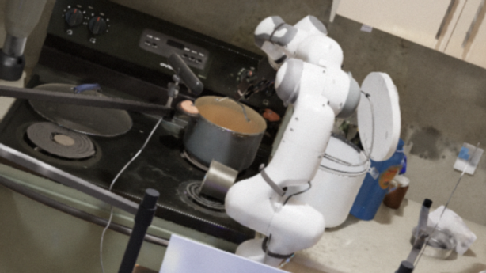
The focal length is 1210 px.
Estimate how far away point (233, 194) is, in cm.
294.9
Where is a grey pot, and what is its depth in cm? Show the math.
Pixel: (230, 145)
Edge pixels: (186, 127), (254, 157)
Size in pixels = sqrt((254 - 186)**2 + (157 - 127)**2) = 74 px
Actual size ~ 22.0 cm
Depth = focal length * actual size / size in pixels = 1210 * 22.0 / 74 = 359.7 cm
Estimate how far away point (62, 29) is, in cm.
367.3
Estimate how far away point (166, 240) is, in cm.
328.9
